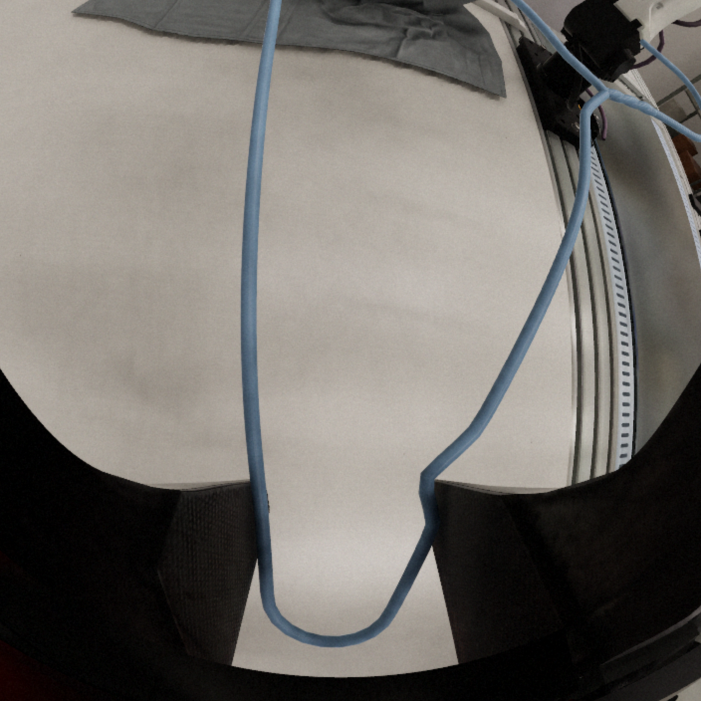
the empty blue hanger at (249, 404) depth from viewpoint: 90 mm.
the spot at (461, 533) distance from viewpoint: 76 mm.
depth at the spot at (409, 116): 268 mm.
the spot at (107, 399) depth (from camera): 174 mm.
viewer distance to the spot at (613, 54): 233 mm.
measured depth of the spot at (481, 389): 249 mm.
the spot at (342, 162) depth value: 240 mm.
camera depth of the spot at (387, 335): 232 mm.
